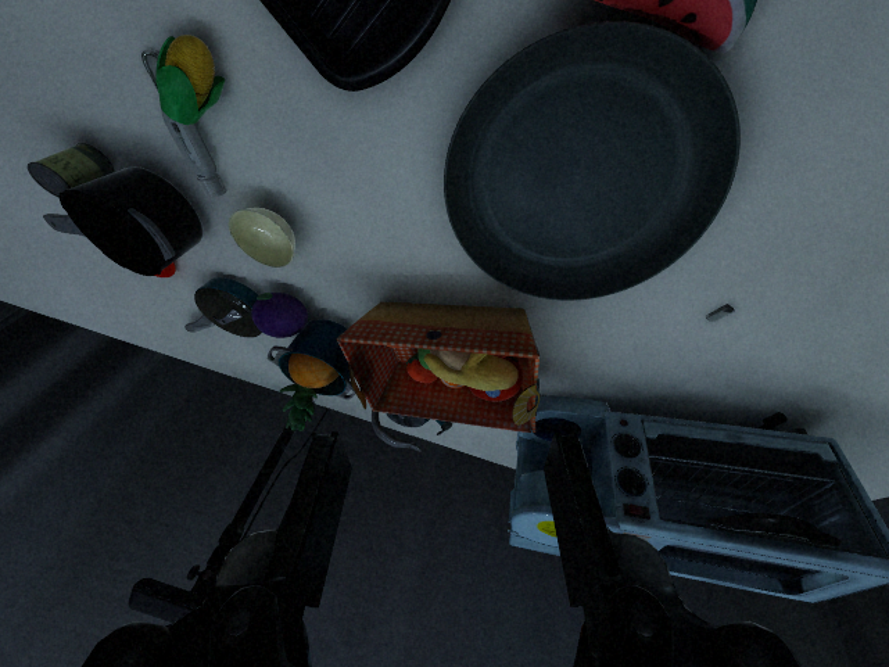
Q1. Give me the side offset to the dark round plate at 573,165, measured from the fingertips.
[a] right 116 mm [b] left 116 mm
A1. a

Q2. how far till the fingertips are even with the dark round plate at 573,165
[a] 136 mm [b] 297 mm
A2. b

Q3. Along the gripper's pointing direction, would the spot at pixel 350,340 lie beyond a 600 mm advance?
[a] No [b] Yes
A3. a

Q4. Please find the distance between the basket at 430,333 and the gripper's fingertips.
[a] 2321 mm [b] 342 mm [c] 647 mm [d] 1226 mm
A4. b

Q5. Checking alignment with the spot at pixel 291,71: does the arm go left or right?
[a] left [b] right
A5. a

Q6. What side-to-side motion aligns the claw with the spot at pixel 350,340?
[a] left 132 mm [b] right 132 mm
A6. a

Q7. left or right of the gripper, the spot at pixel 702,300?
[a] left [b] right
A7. b

